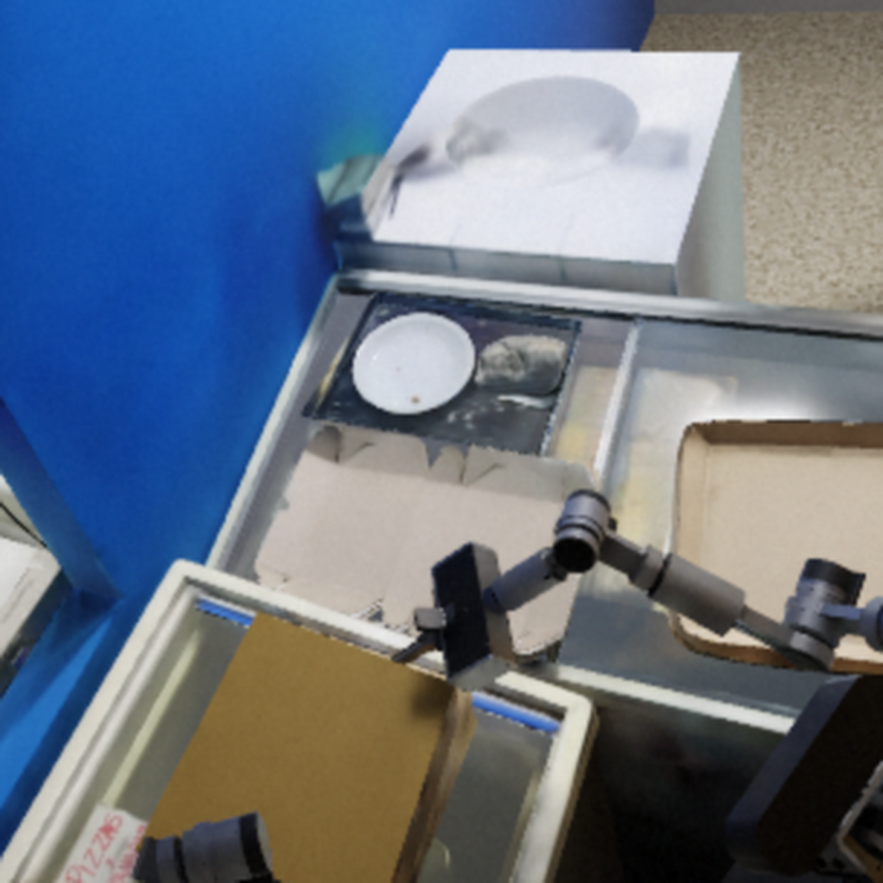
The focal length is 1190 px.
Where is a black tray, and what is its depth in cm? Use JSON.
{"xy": [479, 412], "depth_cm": 199.2}
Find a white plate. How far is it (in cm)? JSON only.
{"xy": [412, 369], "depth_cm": 208.1}
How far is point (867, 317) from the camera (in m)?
1.863
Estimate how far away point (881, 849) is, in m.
0.765
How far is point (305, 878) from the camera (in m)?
1.367
